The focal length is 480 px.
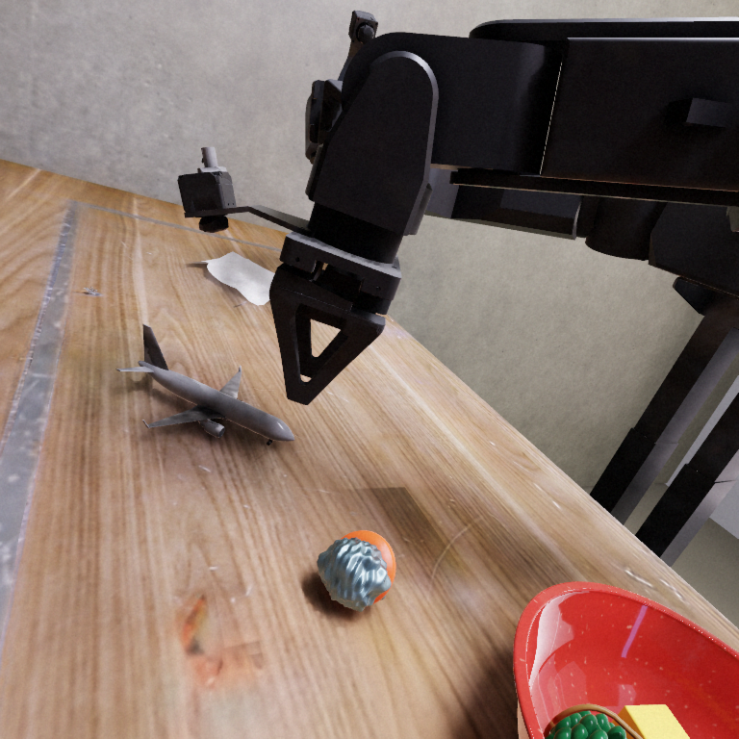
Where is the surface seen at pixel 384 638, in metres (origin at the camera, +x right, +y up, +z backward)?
(0.008, -0.141, -0.251)

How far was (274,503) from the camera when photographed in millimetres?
315

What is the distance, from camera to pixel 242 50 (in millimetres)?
1006

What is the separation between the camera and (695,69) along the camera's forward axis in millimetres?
214

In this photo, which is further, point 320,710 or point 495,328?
point 495,328

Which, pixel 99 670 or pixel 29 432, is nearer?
pixel 99 670

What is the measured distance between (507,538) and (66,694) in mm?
285

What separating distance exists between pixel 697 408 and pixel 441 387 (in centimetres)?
46.7

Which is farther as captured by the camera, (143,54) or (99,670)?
(143,54)

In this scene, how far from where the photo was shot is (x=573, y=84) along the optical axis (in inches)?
9.04

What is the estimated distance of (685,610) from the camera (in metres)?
0.356

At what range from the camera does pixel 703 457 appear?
0.702 m

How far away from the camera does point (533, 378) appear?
1.890 metres

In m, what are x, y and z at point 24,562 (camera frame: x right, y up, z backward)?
(-0.161, -0.090, -0.224)

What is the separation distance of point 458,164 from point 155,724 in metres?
0.284

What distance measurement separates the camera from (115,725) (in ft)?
0.590

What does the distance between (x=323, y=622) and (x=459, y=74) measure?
0.936ft

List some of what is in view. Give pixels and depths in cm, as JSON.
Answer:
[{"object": "grey toy plane", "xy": [216, 404], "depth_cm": 36.4}, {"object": "white cloth", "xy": [242, 277], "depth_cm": 72.8}]
